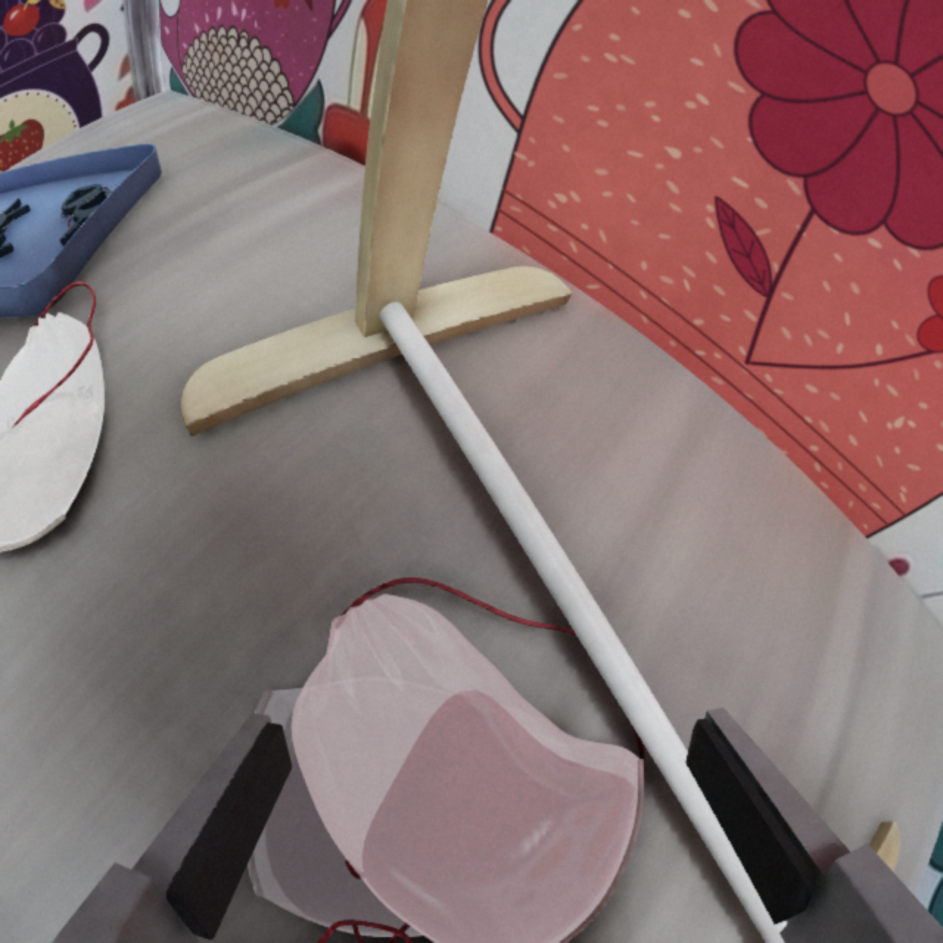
In the tool frame, the wooden clothesline stand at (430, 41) is offset from the fingertips by 1.6 centimetres to the left, 17.6 centimetres up and 4.3 centimetres forward.
Along where the gripper points, the separation between its tips and the white fabric pouch at (34, 394) is 10.2 centimetres.
The alignment correction needed for the pink fabric pouch at (444, 846) in the end effector's frame is 1.2 centimetres to the left and 6.6 centimetres down.
Seen from the camera, the pink fabric pouch at (444, 846) lies at a depth of 11.6 centimetres.
The approach-axis offset between the TCP and pixel (358, 198) is 25.1 centimetres.
